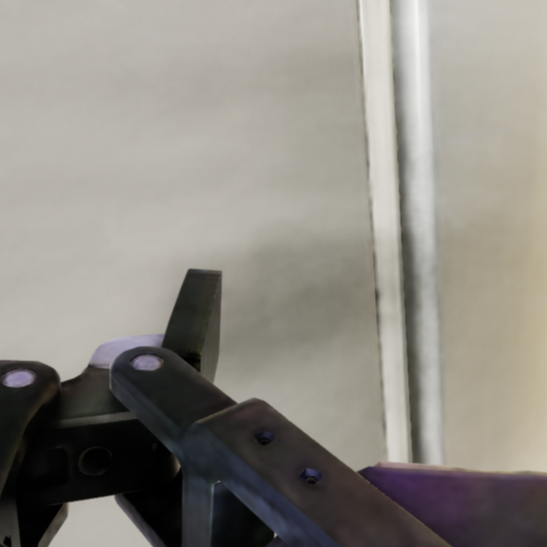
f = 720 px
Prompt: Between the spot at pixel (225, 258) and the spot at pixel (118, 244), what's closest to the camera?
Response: the spot at pixel (118, 244)

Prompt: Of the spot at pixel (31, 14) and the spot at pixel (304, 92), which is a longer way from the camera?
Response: the spot at pixel (304, 92)

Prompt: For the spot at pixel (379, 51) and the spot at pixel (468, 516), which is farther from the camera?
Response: the spot at pixel (379, 51)

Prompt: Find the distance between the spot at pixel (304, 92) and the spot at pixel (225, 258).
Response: 2.4 inches

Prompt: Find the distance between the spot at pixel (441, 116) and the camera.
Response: 11.3 inches

